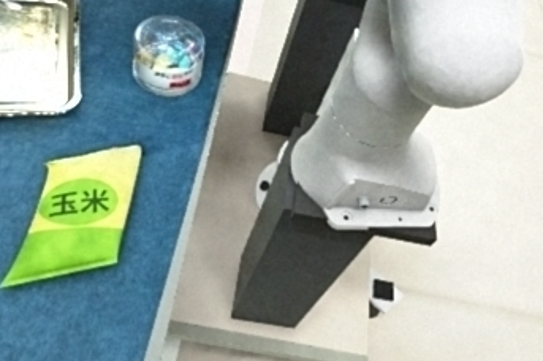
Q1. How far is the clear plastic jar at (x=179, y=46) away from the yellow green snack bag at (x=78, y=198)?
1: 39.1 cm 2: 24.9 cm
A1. 2

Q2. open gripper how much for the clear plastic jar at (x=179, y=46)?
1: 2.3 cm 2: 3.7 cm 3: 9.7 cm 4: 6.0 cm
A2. 3

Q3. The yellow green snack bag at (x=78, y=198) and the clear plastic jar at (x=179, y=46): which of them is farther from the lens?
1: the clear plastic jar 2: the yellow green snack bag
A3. 1

